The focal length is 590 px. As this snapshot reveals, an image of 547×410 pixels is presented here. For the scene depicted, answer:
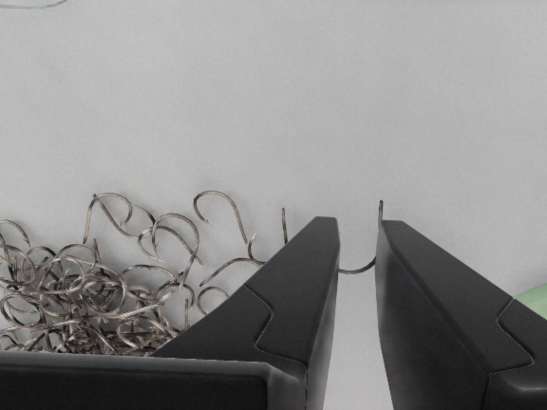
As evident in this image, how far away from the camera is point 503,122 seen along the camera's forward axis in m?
0.12

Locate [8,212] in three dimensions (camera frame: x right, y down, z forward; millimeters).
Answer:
(-64, 2, 145)

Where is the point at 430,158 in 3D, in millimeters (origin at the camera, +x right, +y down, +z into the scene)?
(35, -10, 130)

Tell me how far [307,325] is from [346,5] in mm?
76

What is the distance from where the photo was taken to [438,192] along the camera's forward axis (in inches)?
5.25

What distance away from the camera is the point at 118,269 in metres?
0.15

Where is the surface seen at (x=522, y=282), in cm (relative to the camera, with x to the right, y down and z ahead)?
(6.2, 1.9, 14.3)

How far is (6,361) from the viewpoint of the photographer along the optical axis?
0.107ft

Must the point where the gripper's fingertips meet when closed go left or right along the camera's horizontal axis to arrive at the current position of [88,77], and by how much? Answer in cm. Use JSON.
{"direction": "left", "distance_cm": 5.4}

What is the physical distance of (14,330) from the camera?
0.16m

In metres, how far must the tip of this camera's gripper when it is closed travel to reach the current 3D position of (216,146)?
0.04

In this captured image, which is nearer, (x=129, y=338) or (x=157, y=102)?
(x=157, y=102)

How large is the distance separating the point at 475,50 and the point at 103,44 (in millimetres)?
77

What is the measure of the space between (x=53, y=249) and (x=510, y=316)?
0.385 ft

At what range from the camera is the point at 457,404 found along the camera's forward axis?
62 mm

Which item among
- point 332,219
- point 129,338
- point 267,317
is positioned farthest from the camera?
point 129,338

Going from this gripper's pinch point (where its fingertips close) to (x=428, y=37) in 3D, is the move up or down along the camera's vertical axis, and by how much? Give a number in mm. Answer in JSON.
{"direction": "up", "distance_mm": 42}

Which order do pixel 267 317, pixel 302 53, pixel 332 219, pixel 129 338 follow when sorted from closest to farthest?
pixel 267 317
pixel 332 219
pixel 302 53
pixel 129 338

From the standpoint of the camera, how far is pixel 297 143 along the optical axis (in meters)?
0.13

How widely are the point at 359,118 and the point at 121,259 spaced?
0.07 meters

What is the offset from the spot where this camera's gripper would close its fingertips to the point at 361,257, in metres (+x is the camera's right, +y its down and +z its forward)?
(0.007, 0.006, 0.037)

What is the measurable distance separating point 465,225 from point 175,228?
0.229ft

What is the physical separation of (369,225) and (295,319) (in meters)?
0.08

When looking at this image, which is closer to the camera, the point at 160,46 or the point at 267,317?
the point at 267,317

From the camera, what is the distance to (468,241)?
0.14 meters

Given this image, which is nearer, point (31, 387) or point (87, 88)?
point (31, 387)

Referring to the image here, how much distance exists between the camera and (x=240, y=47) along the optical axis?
0.12 m
